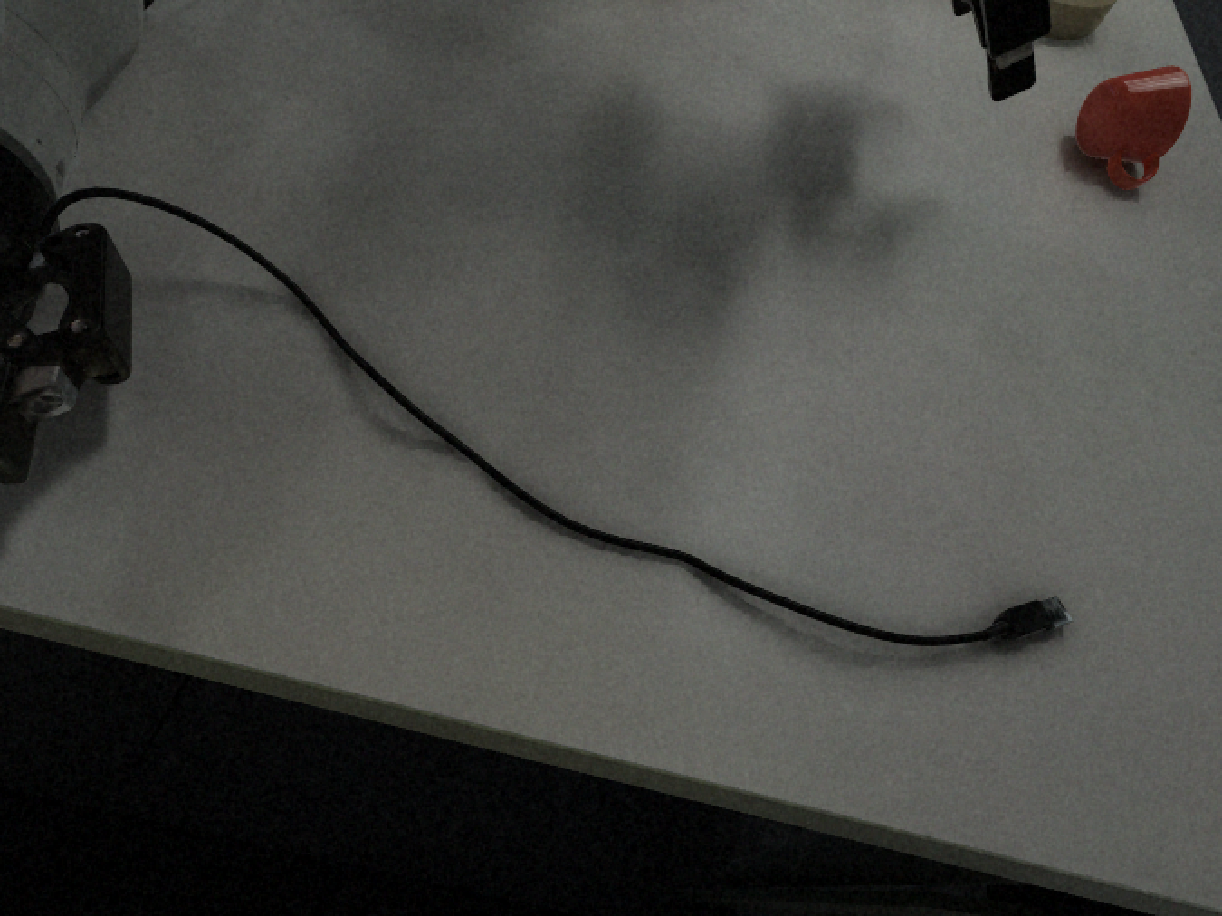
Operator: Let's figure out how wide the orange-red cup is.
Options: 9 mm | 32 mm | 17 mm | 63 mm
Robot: 63 mm
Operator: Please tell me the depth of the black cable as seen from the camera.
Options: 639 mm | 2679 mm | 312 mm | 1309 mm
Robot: 312 mm
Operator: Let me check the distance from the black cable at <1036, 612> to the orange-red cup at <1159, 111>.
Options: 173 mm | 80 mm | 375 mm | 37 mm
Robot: 375 mm
